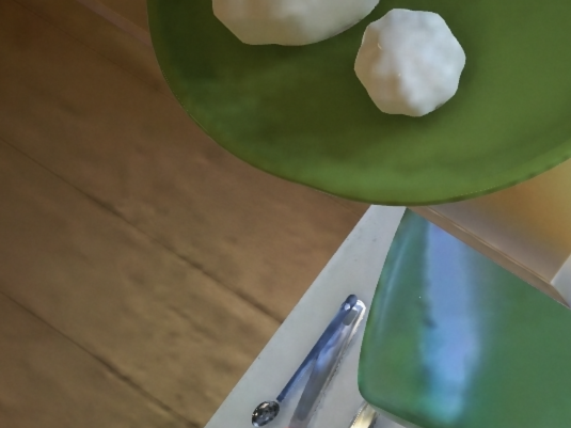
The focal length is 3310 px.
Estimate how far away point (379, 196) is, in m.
1.514
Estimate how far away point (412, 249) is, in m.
1.996
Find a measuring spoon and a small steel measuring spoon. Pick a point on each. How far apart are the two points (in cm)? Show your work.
Measuring spoon: at (363, 416), depth ≈ 221.1 cm
Small steel measuring spoon: at (323, 339), depth ≈ 225.1 cm
Difference across the image ≈ 5.8 cm
Depth difference = 225.1 - 221.1 = 4.0 cm
Total distance = √(difference across the image² + depth difference²) = √(5.8² + 4.0²) = 7.0 cm
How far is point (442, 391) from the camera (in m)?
1.962
